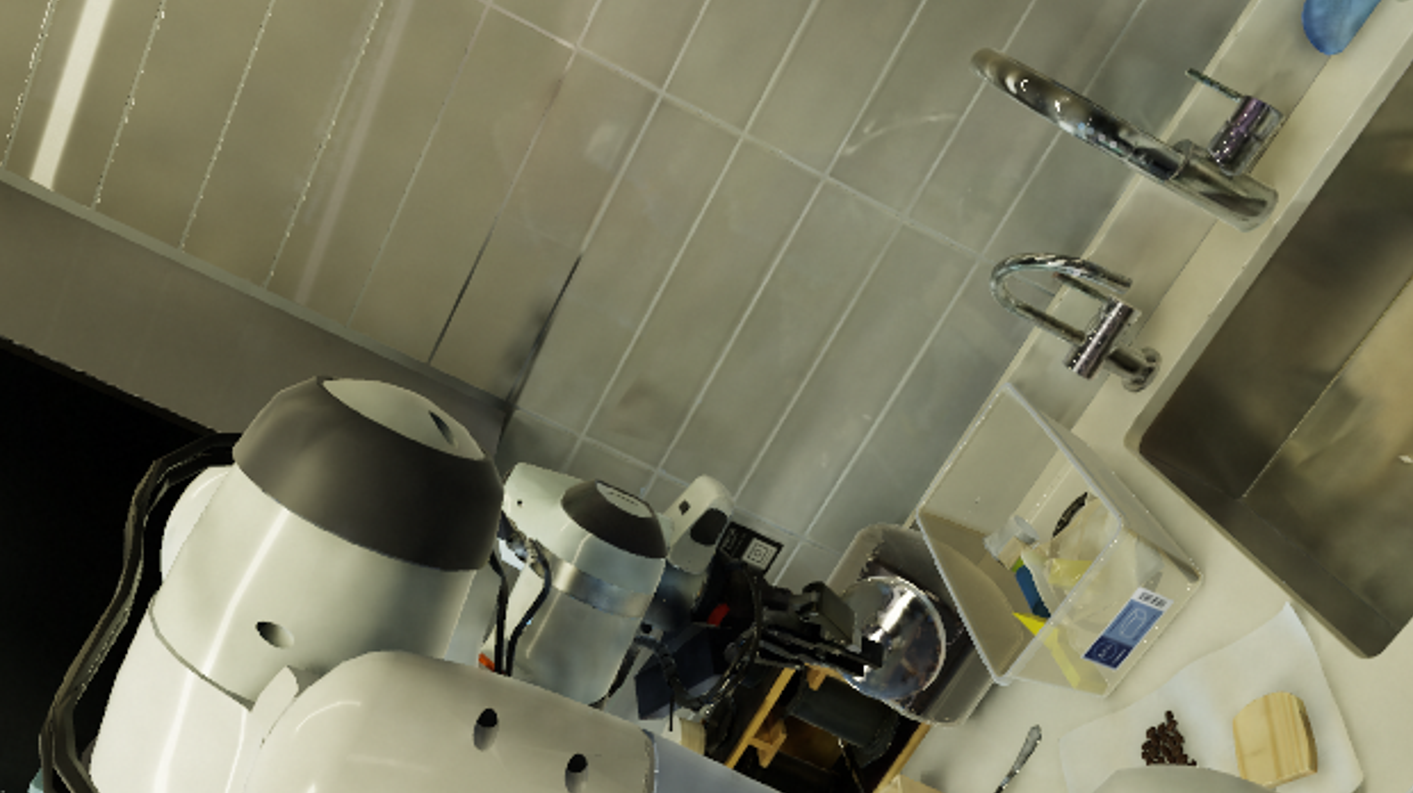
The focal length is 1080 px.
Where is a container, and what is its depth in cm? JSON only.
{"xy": [1106, 634], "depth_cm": 98.4}
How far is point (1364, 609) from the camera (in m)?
0.978
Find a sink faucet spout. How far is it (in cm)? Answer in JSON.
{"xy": [1063, 112], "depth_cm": 90.9}
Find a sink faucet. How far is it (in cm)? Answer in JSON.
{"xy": [1229, 190], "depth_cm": 110.1}
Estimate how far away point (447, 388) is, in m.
1.267
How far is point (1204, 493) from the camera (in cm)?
113.6
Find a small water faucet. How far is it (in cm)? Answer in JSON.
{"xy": [1106, 340], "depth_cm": 116.1}
